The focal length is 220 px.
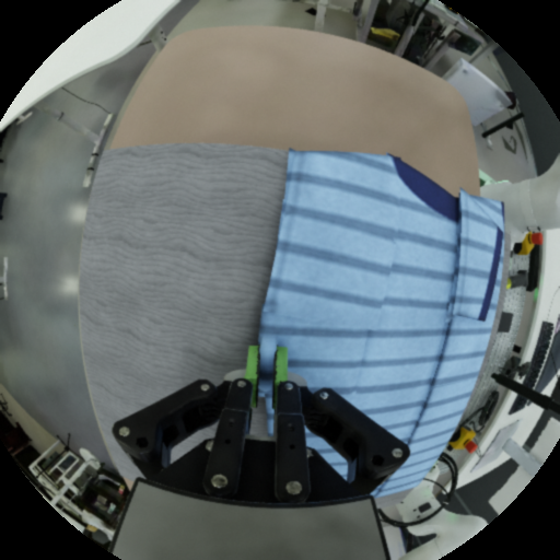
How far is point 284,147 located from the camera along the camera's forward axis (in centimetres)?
23.5

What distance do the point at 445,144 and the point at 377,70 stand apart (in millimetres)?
166

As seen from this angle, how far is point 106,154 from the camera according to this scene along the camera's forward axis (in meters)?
0.145

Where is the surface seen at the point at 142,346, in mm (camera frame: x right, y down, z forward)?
(-120, 58, 163)

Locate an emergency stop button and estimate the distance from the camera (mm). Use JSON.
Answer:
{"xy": [461, 442], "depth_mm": 398}

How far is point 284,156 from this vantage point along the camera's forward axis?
0.151 metres

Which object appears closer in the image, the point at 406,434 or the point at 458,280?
the point at 458,280

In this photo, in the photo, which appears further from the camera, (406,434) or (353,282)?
(406,434)

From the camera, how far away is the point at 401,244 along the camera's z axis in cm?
15.2

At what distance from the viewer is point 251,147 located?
0.490ft

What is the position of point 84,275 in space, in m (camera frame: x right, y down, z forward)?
(-0.189, -0.005, 0.156)

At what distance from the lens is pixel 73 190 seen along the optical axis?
1.066 meters

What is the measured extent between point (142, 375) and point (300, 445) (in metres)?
0.168

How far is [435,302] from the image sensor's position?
15.8 centimetres

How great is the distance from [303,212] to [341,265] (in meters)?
0.045

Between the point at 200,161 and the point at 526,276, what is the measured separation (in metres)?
0.843

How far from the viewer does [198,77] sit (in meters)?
0.220
